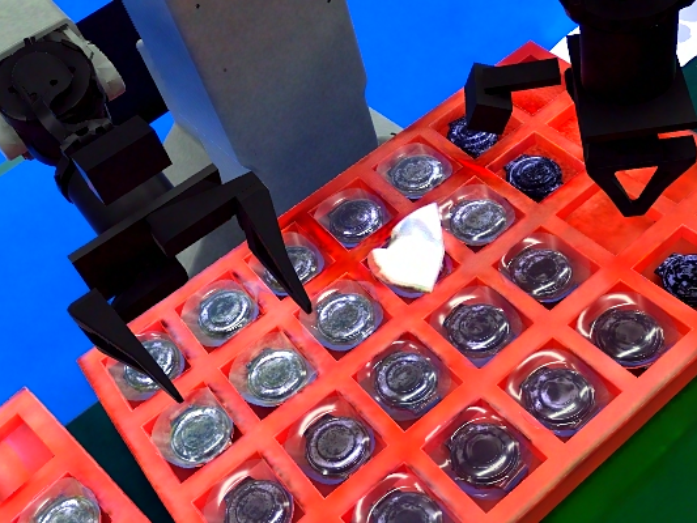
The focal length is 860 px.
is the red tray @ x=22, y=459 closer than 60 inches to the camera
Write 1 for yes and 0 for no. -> 1
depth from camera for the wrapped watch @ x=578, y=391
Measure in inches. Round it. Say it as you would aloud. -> Twenty-three inches.
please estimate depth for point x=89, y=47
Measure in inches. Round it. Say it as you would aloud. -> Twenty-three inches.
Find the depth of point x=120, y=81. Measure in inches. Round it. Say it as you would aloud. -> Twenty-three inches.
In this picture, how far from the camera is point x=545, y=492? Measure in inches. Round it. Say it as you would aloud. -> Twenty-two inches.
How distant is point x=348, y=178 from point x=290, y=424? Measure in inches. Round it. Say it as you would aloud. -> Ten inches.
